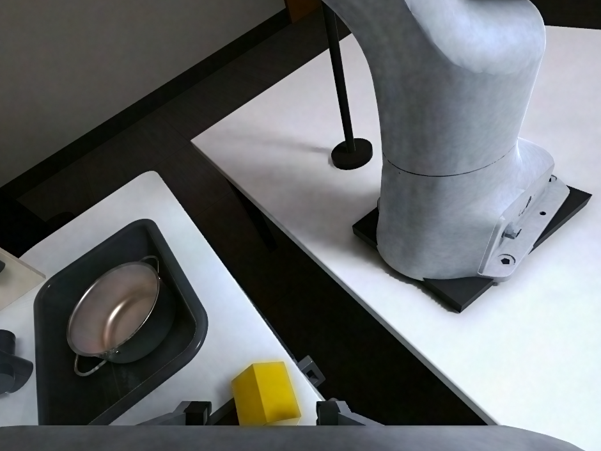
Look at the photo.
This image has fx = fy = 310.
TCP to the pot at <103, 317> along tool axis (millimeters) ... 245
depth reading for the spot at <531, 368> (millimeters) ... 291
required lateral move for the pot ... left
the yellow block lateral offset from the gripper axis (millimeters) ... 5 to the right
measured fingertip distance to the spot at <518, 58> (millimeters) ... 257
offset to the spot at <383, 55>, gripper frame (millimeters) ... 76 to the right, 218 up, 32 forward
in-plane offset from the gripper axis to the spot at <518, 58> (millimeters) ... 154 to the right, 205 up
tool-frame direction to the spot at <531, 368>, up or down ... down
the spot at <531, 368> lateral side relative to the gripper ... right
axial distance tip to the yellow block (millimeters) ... 42
